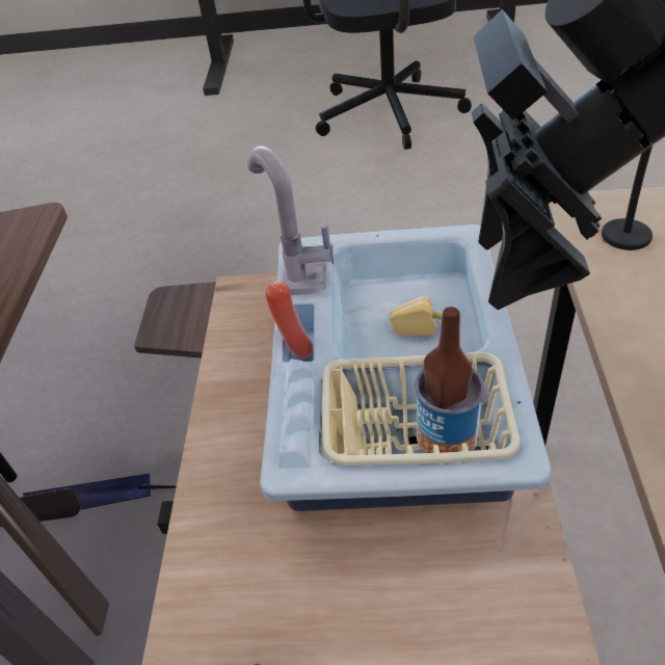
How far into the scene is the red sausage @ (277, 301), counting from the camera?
The camera is separated from the red sausage @ (277, 301) by 70.1 cm.

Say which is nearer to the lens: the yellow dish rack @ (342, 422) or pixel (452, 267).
Weighing the yellow dish rack @ (342, 422) against pixel (452, 267) for camera distance, the nearer is the yellow dish rack @ (342, 422).

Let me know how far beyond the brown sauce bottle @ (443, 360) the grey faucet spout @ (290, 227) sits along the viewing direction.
The distance from the camera to the grey faucet spout @ (290, 227) exceeds that to the brown sauce bottle @ (443, 360) by 16.3 cm.

